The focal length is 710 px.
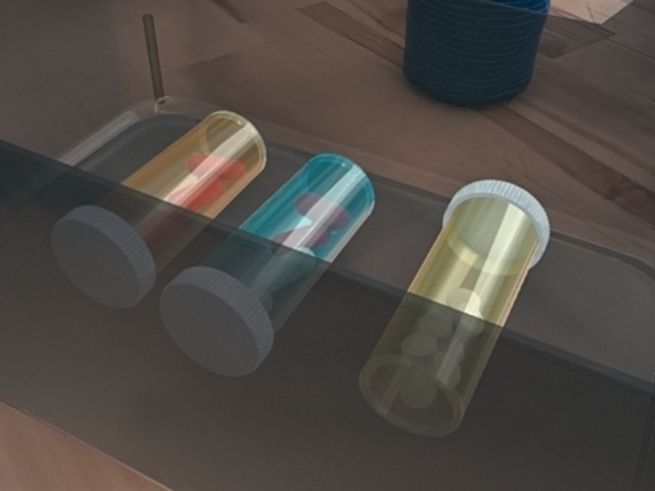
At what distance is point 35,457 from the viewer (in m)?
0.149

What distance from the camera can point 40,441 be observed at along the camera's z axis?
15.2 centimetres

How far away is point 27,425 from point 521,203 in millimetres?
124

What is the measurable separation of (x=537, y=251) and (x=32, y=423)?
4.91 inches

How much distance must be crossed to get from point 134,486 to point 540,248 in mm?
109

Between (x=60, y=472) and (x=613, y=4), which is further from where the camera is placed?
(x=613, y=4)

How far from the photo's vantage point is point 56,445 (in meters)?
0.151

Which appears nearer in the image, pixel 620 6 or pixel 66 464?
pixel 66 464

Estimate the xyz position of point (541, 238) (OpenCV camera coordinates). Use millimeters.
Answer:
(53, -2, 176)

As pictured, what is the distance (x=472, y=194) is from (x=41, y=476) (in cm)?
11.6

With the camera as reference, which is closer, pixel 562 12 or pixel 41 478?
pixel 41 478

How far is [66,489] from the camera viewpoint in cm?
14.4

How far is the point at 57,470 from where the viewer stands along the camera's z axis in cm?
14.7

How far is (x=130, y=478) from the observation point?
5.75 inches

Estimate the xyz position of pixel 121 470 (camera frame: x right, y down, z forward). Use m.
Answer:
(-0.042, 0.047, 0.147)

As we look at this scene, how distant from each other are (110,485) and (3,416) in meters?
0.031

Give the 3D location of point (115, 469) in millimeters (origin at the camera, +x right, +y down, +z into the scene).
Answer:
(-44, 46, 147)

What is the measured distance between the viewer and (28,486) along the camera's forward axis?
0.473 feet

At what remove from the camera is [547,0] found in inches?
9.57

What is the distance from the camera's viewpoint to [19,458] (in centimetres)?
14.9
